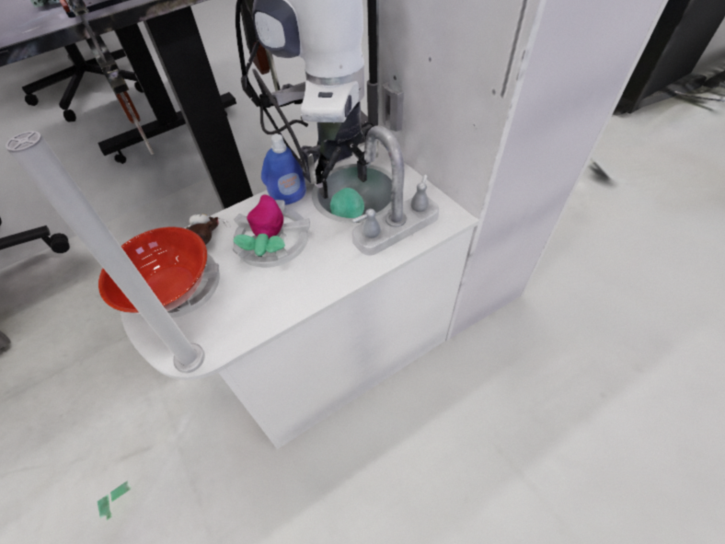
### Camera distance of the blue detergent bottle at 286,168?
68.6 centimeters

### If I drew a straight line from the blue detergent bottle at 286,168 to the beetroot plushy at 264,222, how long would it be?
11.1 centimeters

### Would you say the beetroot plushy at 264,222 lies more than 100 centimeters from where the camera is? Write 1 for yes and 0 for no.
0

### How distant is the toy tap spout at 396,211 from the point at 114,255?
41.8 centimeters

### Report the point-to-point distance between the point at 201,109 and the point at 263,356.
52.9 centimeters

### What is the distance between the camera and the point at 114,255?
36.3 centimeters

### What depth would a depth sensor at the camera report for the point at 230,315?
59.6 centimeters

